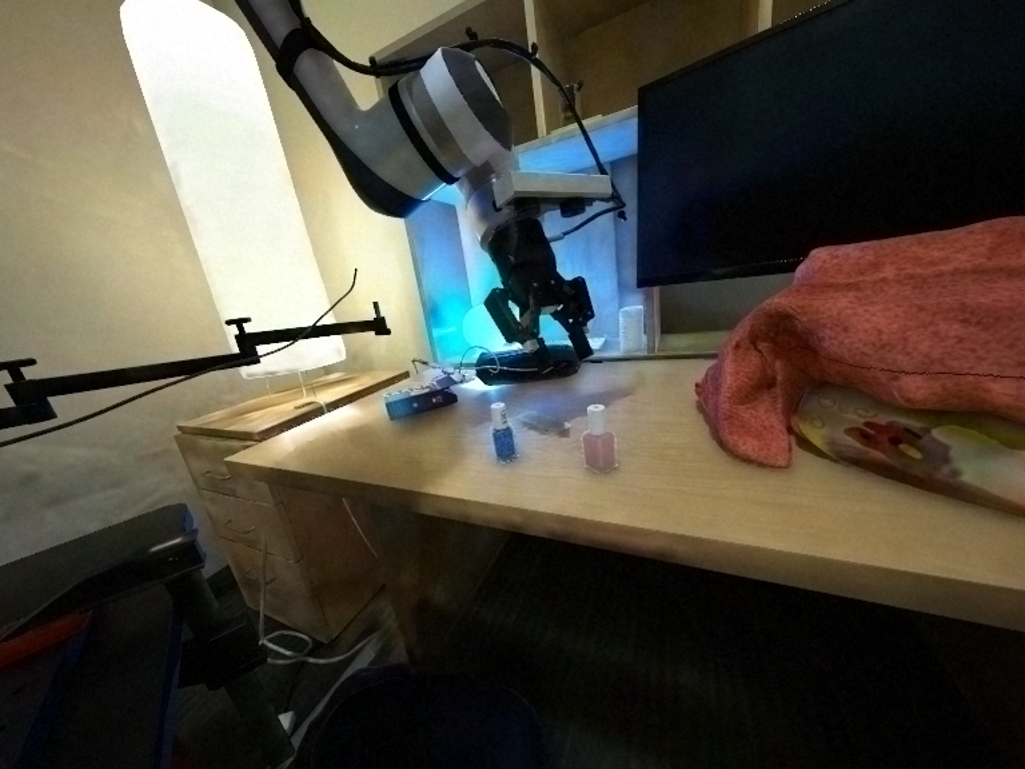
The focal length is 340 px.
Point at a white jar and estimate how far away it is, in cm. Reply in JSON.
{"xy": [633, 334], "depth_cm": 78.2}
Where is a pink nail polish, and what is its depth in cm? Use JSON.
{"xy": [593, 446], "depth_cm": 35.0}
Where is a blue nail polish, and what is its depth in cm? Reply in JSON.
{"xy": [505, 438], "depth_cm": 39.7}
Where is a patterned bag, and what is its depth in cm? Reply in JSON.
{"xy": [946, 445], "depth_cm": 24.8}
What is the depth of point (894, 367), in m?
0.247
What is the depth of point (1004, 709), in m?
0.619
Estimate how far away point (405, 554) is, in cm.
83.1
